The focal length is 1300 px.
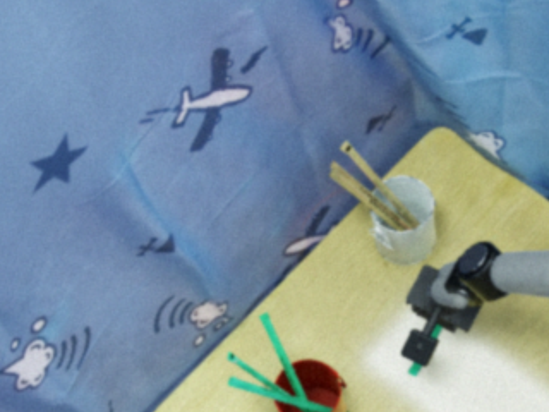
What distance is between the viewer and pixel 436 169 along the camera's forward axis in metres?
2.094

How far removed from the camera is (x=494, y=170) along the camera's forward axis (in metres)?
2.078

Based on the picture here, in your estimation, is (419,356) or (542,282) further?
(419,356)

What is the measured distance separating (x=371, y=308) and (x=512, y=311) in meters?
0.214

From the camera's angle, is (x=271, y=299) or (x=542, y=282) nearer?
(x=542, y=282)

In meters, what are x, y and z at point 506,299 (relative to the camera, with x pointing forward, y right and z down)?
(1.971, 0.355, 0.143)

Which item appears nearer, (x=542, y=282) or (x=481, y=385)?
(x=542, y=282)

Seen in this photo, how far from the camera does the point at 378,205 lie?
195.2 cm

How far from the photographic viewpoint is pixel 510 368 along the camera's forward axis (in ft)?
6.296

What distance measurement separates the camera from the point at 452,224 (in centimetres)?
204.4

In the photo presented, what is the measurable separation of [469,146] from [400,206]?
199mm

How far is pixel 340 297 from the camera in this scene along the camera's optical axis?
2011mm

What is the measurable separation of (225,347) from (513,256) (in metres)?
0.536

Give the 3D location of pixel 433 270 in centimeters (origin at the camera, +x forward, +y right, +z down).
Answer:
(189.5, 23.3, 9.4)

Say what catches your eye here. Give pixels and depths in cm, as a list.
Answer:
- green straw (258, 388): 179.4 cm
- tan straw (349, 151): 191.6 cm

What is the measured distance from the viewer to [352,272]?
2.029 metres

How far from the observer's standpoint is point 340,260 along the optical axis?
2.042 metres

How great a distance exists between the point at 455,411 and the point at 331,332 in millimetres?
225
